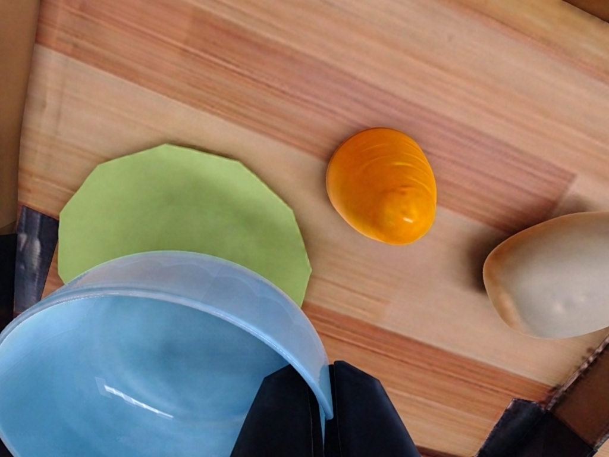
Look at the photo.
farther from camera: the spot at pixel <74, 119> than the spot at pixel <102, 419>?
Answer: yep
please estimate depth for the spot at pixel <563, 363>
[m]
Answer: 0.169
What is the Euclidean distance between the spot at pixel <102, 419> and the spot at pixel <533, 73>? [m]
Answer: 0.171
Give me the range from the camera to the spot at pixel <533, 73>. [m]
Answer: 0.124
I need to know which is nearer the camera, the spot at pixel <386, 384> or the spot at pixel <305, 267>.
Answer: spot at pixel <305, 267>
